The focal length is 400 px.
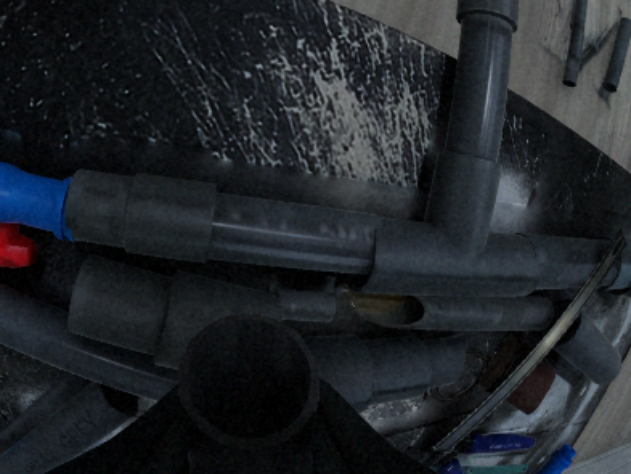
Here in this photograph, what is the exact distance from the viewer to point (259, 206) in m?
0.153

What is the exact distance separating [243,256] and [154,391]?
0.075 meters

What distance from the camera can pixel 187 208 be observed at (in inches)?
5.49

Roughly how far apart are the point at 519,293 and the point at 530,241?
0.092 ft

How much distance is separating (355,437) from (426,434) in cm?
22.3

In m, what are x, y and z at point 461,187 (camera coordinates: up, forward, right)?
(0.021, 0.172, 0.066)

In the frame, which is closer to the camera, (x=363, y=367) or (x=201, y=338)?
(x=201, y=338)

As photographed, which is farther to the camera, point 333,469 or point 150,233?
point 150,233

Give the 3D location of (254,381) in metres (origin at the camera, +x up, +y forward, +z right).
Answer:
(-0.033, 0.086, -0.013)

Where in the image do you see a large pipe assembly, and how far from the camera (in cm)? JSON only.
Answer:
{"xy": [456, 219], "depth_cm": 17.4}

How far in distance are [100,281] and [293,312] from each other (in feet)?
0.277

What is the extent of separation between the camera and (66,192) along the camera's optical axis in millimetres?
129

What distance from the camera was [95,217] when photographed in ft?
0.429

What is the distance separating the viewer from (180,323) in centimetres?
14.0

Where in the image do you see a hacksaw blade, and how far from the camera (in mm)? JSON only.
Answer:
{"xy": [429, 460], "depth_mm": 233}

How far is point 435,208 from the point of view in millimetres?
181

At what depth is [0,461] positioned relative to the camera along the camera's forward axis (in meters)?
0.155

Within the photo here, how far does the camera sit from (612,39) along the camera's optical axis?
0.555 m

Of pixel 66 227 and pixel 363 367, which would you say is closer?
pixel 66 227
